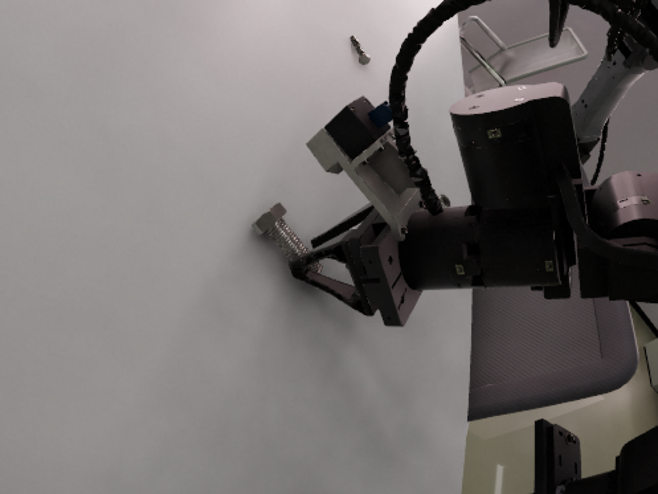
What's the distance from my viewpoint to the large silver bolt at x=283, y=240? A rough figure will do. Depth: 38 centimetres.
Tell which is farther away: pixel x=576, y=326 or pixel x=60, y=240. Pixel x=576, y=326 sits farther back.
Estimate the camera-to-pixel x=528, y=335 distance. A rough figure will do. About 49 centimetres.
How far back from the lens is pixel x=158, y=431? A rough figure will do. 26 centimetres, roughly.
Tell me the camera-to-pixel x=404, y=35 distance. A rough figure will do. Roughly 86 centimetres from the viewpoint.
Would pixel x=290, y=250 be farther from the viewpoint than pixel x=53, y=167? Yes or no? Yes.
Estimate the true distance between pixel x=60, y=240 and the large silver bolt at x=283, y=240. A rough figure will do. Estimated: 17 centimetres.
